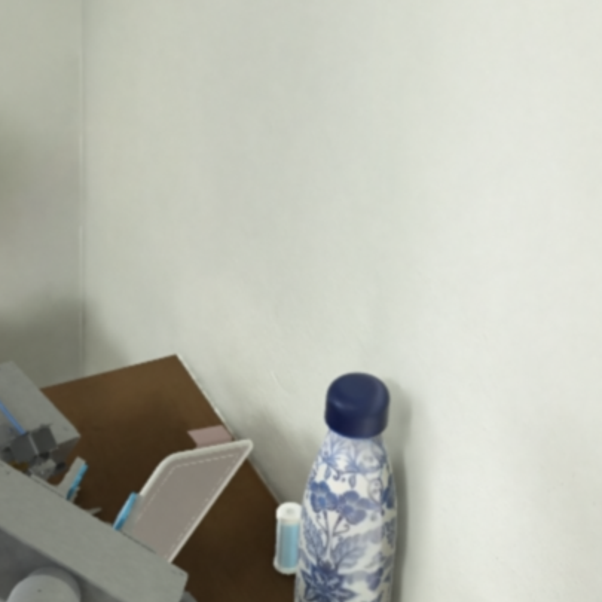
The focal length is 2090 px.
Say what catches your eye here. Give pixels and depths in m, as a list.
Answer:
- blue floral bottle (358, 547): 1.561 m

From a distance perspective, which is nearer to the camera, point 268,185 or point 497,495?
point 497,495

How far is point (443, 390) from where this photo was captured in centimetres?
149.4

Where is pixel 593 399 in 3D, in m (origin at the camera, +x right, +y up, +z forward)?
(0.183, -0.061, 1.306)

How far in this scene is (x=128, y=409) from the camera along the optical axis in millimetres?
1914

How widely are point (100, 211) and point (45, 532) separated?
2.837ft

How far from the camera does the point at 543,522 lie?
4.591 feet

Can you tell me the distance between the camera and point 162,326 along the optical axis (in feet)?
6.611

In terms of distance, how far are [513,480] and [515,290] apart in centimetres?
14.1

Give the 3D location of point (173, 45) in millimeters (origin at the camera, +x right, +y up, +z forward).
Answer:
(-112, 223, 1834)

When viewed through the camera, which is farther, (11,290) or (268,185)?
(11,290)

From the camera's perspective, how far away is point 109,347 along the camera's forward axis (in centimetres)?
218.1

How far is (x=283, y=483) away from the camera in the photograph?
1.815 metres

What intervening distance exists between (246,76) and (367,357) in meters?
0.265

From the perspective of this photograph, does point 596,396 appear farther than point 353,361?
No

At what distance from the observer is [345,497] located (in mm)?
1540

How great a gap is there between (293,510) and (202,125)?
34.5 cm

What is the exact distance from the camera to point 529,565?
1.430 meters
